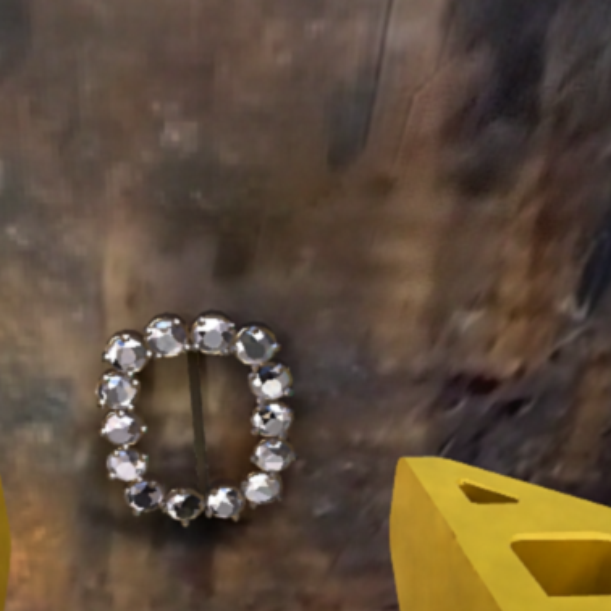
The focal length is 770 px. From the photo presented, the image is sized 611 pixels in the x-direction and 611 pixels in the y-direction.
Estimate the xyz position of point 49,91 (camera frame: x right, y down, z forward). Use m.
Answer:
(-0.029, -0.024, 0.083)

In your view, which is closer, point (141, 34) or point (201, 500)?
point (141, 34)

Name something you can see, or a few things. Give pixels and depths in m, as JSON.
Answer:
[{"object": "silver rhinestone buckle", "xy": [162, 338], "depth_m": 0.094}]

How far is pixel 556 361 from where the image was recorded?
0.107 m

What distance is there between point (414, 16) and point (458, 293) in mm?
35

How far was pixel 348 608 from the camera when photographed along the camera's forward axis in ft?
0.403

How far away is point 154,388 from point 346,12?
2.08 inches

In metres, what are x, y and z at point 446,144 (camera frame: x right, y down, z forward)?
(0.016, -0.019, 0.092)

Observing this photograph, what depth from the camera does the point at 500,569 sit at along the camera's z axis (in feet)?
0.216

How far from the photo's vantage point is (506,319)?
4.07 inches

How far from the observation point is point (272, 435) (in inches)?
4.07

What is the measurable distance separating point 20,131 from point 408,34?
0.045 metres

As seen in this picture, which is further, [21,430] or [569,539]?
[21,430]

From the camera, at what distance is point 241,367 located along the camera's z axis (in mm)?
102

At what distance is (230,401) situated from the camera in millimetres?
104

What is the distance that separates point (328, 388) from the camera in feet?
0.344

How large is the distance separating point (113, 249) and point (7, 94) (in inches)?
0.87
